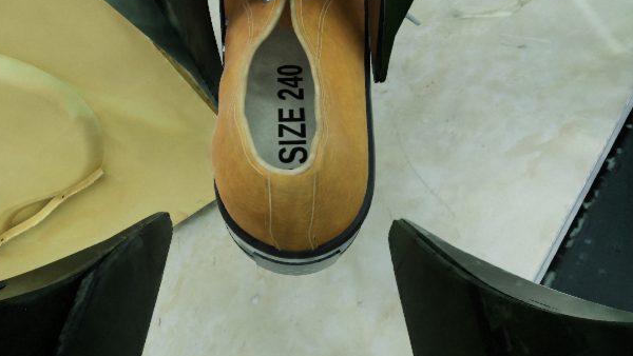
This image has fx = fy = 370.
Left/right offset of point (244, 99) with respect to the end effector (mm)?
left by 12
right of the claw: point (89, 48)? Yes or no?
No.
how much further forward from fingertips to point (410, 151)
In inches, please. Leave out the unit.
5.6
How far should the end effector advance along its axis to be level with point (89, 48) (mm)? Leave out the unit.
143
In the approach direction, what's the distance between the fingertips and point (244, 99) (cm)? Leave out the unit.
1.7
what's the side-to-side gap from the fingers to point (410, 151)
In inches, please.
right by 4.3
